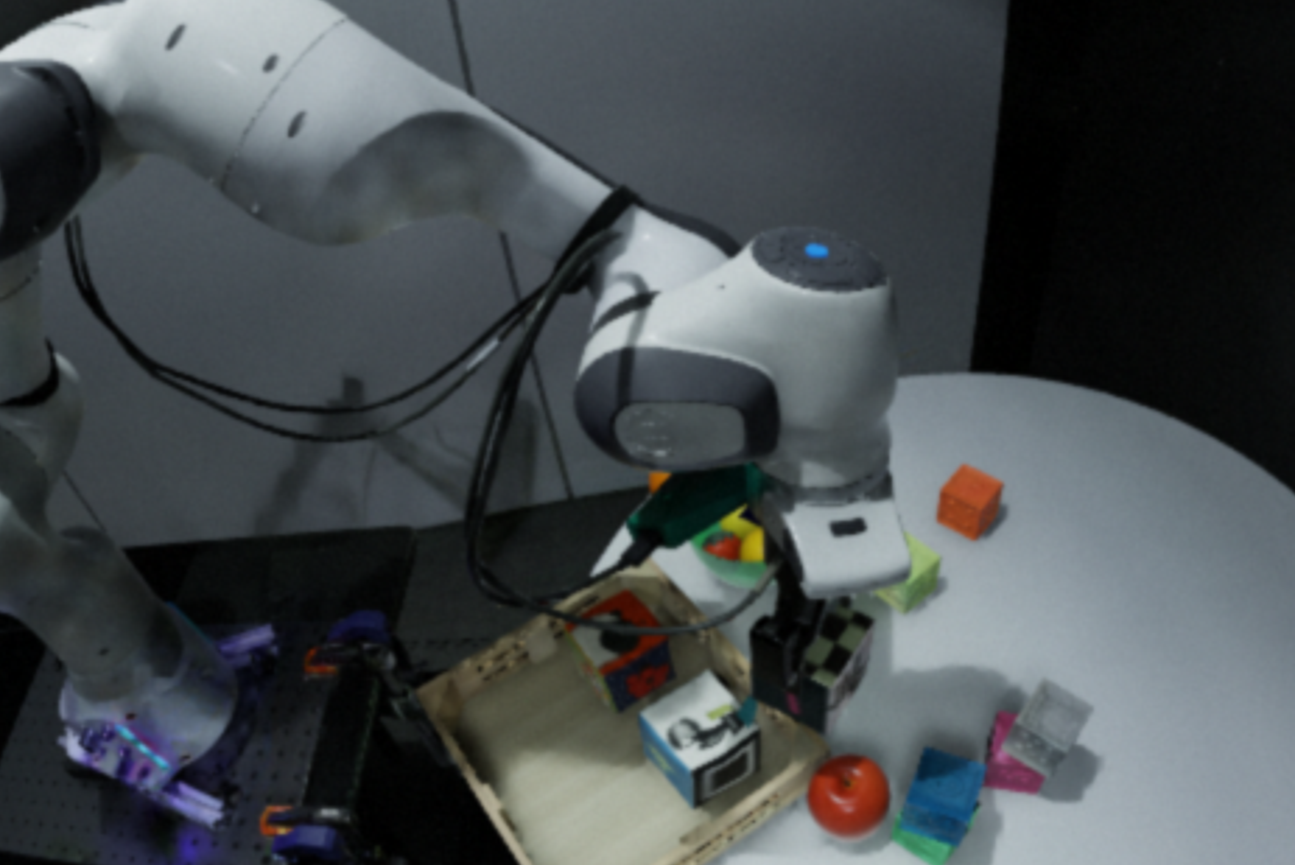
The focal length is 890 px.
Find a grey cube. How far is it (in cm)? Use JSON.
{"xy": [1058, 726], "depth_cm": 71.6}
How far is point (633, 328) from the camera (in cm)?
45.3
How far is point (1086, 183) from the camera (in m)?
1.56
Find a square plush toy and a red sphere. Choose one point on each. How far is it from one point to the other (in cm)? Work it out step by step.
Square plush toy: pixel (700, 715), depth ≈ 76.7 cm
Red sphere: pixel (837, 810), depth ≈ 71.8 cm
Gap in the image plane ≈ 13.8 cm
Depth gap = 76.7 - 71.8 = 4.9 cm
Total distance = sqrt(gap in the image plane^2 + depth gap^2) = sqrt(13.8^2 + 4.9^2) = 14.6 cm
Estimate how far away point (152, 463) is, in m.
1.73
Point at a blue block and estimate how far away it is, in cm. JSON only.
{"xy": [938, 813], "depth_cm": 67.2}
